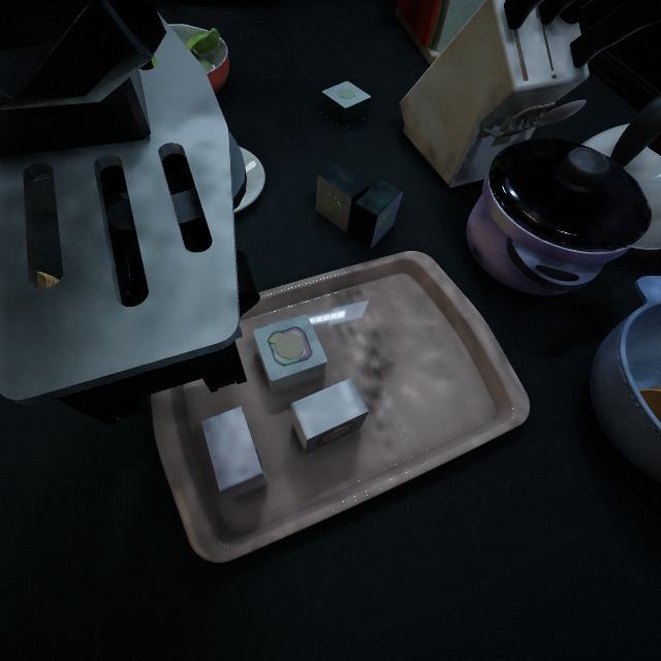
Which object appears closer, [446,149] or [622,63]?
[446,149]

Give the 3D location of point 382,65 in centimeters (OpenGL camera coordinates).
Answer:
(6.4, 32.7, -45.7)

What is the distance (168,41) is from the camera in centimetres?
11.4

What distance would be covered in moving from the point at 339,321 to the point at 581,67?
0.827 ft

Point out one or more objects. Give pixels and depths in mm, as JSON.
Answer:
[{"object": "dark pot lid", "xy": [603, 219], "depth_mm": 242}, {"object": "white block", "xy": [332, 409], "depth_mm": 196}, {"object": "dark green block", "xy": [328, 200], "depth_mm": 302}, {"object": "purple pot", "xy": [491, 232], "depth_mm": 275}, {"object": "knife", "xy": [516, 12], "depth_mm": 239}]

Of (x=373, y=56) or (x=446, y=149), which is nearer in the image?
(x=446, y=149)

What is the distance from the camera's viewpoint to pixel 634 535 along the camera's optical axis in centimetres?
21.3

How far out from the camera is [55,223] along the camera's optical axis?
29.5cm

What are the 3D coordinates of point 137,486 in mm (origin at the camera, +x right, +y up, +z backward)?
(-107, -87, -206)

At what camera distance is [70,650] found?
171mm

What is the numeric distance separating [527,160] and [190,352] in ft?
0.94

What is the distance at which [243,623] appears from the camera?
0.592 ft

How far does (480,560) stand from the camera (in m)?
0.20

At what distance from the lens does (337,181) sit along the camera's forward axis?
0.950 feet

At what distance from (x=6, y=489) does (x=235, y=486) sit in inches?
5.25

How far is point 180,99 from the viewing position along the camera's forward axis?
4.02 inches

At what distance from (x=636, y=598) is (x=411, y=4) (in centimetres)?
62.9

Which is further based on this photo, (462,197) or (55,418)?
(462,197)
